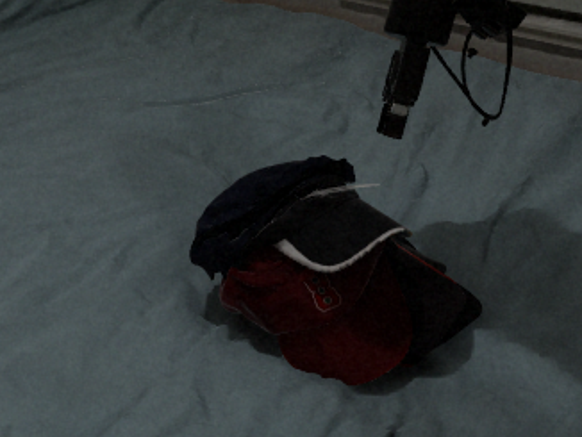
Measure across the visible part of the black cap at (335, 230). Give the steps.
Real size ~ 17.1 cm
Endpoints: (251, 239), (399, 224)
Size in pixels = sqrt((399 - 251)**2 + (239 - 224)**2) = 149 px
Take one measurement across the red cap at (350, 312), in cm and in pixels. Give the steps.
Real size ~ 18.3 cm
Endpoints: (248, 317), (408, 310)
Size in pixels = sqrt((408 - 248)**2 + (317 - 310)**2) = 160 px
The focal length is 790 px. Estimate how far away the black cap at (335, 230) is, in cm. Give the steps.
Depth = focal length * real size / size in pixels = 790 * 17.1 / 149 = 90.7 cm
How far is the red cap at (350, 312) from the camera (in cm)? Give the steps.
Depth = focal length * real size / size in pixels = 790 * 18.3 / 160 = 90.4 cm
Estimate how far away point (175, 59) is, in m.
1.803
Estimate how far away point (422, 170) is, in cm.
130.0
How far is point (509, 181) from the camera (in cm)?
123.7
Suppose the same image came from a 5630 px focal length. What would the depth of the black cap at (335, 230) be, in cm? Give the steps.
Depth = focal length * real size / size in pixels = 5630 * 17.1 / 149 = 646.1 cm
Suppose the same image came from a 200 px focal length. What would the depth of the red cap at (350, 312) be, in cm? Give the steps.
Depth = focal length * real size / size in pixels = 200 * 18.3 / 160 = 22.9 cm
